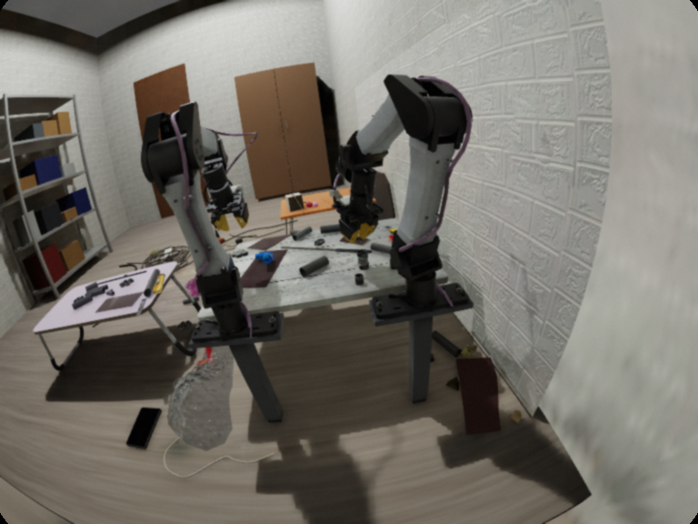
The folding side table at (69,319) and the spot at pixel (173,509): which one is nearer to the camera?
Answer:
spot at pixel (173,509)
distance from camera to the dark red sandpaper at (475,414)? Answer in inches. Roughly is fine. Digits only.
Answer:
26
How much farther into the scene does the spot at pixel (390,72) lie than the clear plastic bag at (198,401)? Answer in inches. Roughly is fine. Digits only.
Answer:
21
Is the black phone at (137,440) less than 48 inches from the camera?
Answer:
yep
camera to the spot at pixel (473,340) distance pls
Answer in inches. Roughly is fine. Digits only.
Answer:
36
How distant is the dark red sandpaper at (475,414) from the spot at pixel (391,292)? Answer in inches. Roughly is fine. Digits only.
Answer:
16
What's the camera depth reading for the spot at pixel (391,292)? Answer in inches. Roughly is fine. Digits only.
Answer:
28
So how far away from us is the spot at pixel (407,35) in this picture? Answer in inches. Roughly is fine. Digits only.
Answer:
37
